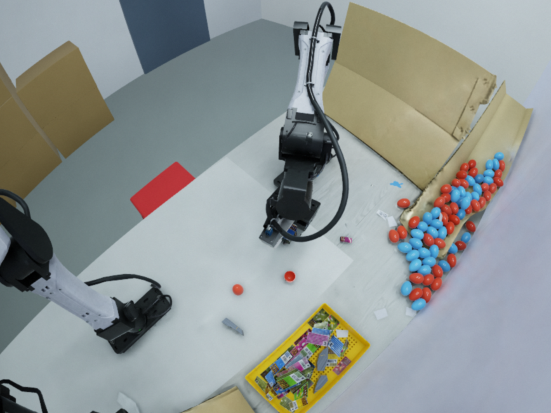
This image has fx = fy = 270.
Between the point at (432,143) and the point at (137,148), which is further from where the shot was taken? Answer: The point at (137,148).
Along the viewing direction, how far away is the yellow tray @ (360,345)? Answer: Around 0.546 metres.
Would you say the point at (306,377) sits under 0.2 metres away from the camera? Answer: No.
Which is more close to camera, the point at (399,26) or the point at (482,136)? Answer: The point at (399,26).
What's the depth to the point at (412,311)? Answer: Around 0.585 metres.
